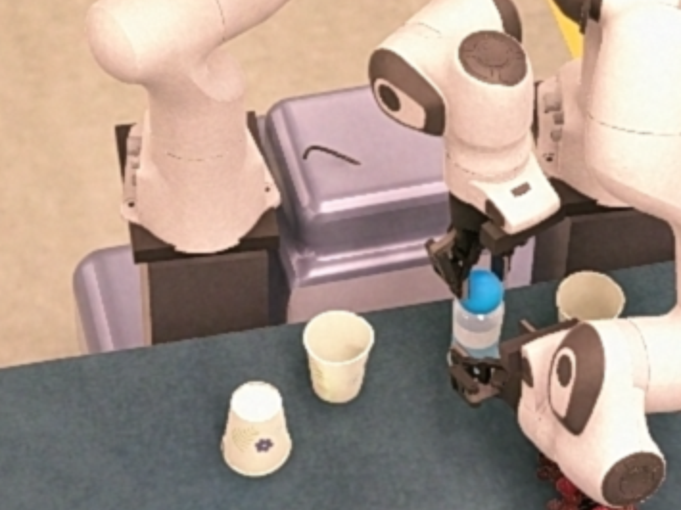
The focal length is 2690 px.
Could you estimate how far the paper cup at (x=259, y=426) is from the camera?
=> 2.87 m
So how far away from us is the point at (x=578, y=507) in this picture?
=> 2.90 m
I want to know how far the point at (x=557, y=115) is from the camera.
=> 3.16 m
